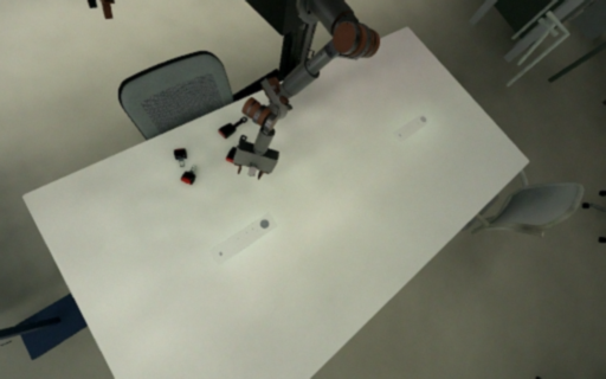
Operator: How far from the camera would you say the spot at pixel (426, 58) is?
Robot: About 5.5 feet
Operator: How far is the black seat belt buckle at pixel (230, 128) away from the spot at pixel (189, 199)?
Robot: About 1.3 feet
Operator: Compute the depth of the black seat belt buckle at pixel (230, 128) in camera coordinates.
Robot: About 3.9 feet
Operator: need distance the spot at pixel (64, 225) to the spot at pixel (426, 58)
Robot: About 7.1 feet
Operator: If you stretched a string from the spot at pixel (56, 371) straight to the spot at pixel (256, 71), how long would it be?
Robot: About 8.0 feet
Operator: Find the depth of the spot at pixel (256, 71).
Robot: About 7.4 feet
